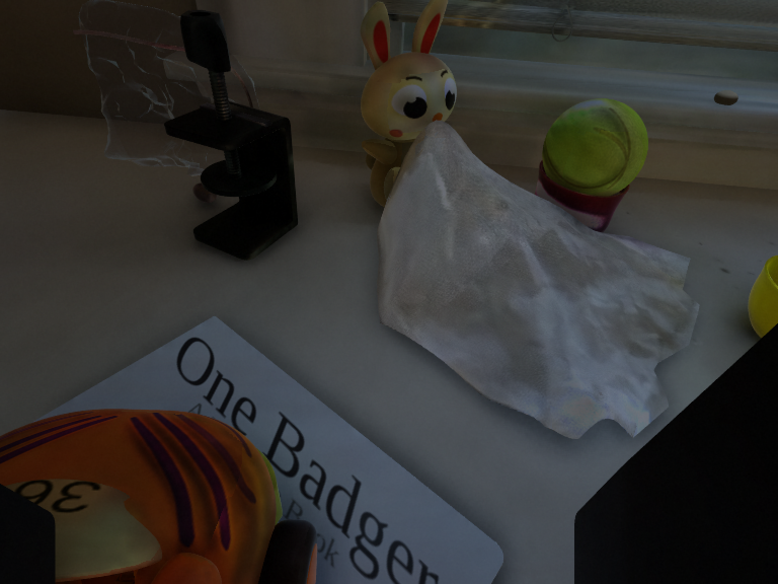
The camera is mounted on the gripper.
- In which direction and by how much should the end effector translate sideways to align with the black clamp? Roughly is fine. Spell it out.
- Left by seven centimetres
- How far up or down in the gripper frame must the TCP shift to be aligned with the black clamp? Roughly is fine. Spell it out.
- Up by twelve centimetres
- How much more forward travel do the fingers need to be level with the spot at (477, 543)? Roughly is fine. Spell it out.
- Eight centimetres
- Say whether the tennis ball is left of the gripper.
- No
